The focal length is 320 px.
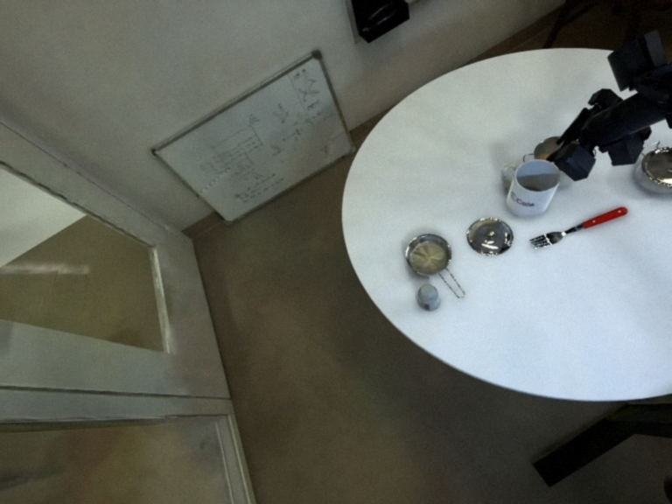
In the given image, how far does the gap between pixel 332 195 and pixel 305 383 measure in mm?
998

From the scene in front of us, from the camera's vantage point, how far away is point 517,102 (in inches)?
33.52

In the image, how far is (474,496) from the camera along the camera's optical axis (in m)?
1.107

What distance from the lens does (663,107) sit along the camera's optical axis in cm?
45.6

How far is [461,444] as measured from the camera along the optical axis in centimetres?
117.9

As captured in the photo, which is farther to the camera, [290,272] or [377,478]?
[290,272]

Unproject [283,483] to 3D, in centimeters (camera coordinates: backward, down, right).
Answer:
(-129.5, 92.8, -21.2)

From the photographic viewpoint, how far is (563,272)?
0.646 metres

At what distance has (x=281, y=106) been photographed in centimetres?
155.6

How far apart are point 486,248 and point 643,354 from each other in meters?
0.309

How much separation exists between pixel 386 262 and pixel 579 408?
0.964m

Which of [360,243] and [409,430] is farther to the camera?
[409,430]

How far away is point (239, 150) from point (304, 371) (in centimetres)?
112.7

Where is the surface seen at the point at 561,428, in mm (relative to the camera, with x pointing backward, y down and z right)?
(-1116, 609, 779)

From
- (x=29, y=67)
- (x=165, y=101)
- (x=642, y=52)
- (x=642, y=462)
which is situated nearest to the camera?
(x=642, y=52)

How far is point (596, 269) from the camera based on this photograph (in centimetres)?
63.2

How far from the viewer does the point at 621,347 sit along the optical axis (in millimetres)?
568
